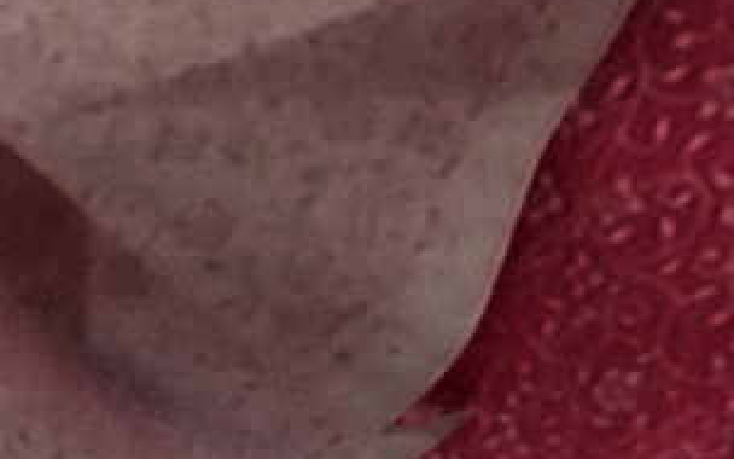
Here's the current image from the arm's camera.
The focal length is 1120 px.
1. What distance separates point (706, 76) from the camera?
About 161 mm
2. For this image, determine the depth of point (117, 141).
About 156 mm
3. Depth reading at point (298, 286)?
About 163 mm
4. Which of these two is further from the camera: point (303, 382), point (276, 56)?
Point (303, 382)
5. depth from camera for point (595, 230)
About 172 mm
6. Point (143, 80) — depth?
About 156 mm
